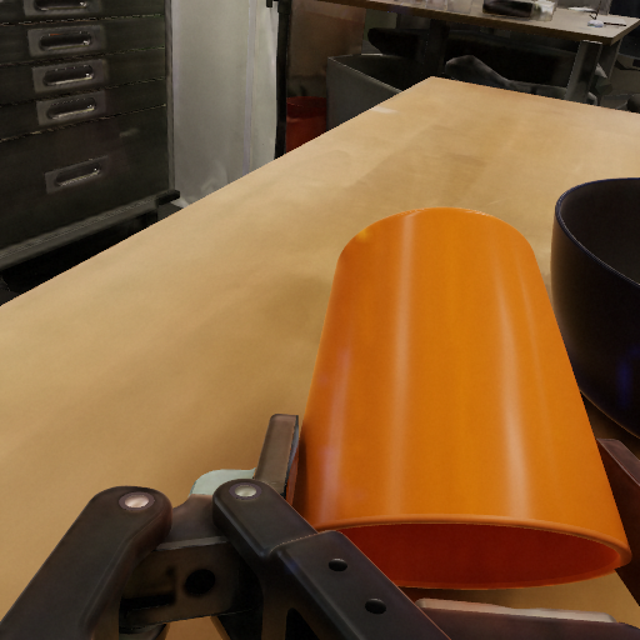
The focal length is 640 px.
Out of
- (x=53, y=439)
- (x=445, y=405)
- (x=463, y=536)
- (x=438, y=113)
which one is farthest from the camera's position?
(x=438, y=113)

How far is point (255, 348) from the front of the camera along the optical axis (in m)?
0.272

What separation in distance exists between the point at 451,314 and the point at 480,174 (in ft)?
1.340

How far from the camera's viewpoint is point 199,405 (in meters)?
0.236

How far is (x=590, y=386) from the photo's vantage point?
9.71 inches

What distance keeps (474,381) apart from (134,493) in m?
0.069

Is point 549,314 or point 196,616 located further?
point 549,314

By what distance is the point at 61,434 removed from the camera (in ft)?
0.708

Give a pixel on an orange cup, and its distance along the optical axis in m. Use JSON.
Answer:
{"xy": [470, 363], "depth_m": 0.132}

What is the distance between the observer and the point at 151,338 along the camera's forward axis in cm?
27.0

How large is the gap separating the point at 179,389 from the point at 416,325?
0.425 ft

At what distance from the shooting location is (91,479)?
200 mm

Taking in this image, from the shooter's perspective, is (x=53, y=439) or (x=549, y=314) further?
(x=53, y=439)

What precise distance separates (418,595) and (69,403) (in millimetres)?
137

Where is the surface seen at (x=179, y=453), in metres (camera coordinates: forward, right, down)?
(0.214, -0.047, 0.045)

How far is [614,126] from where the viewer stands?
72.6 cm

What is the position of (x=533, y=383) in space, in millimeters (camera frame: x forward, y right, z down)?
(133, 44, 13)

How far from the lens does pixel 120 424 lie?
0.223m
